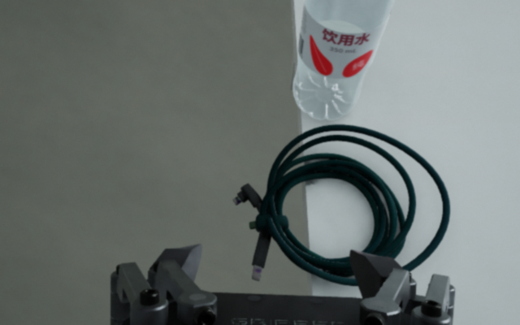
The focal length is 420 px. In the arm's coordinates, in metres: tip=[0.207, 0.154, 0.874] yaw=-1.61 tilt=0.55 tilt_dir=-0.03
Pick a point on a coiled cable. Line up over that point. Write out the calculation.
Coiled cable: pixel (296, 253)
Where the gripper would land: below the picture
Offset right in the picture ≈ 0.016 m
Offset up in the picture ≈ 0.011 m
Picture right, in the arm's axes = (cos(yaw), sin(yaw)) = (cos(-1.61), sin(-1.61)) = (-0.039, -0.999)
Picture up, in the arm's axes = (-sin(yaw), cos(yaw)) = (0.999, -0.039)
Move = offset right × picture right + offset up × picture up = 0.016 × (-0.039, -0.999) + 0.011 × (0.999, -0.039) = (0.010, -0.016) m
New position = tip + move = (0.207, 0.154) + (0.010, -0.016) = (0.217, 0.138) m
Length of the move = √(0.010² + (-0.016)²) = 0.019 m
Lined up before moving (within 0.02 m)? 0.019 < 0.02, so yes
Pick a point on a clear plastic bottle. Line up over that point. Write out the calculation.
Clear plastic bottle: pixel (344, 43)
Where the gripper would land: below the picture
Offset right in the picture ≈ 0.040 m
Offset up in the picture ≈ 0.128 m
Picture right, in the arm's axes = (cos(yaw), sin(yaw)) = (cos(-1.61), sin(-1.61)) = (-0.039, -0.999)
Picture up, in the arm's axes = (-sin(yaw), cos(yaw)) = (0.999, -0.039)
Move = offset right × picture right + offset up × picture up = 0.040 × (-0.039, -0.999) + 0.128 × (0.999, -0.039) = (0.126, -0.045) m
New position = tip + move = (0.207, 0.154) + (0.126, -0.045) = (0.333, 0.109) m
Length of the move = √(0.126² + (-0.045)²) = 0.134 m
Lined up before moving (within 0.02 m)? 0.134 ≥ 0.02, so no
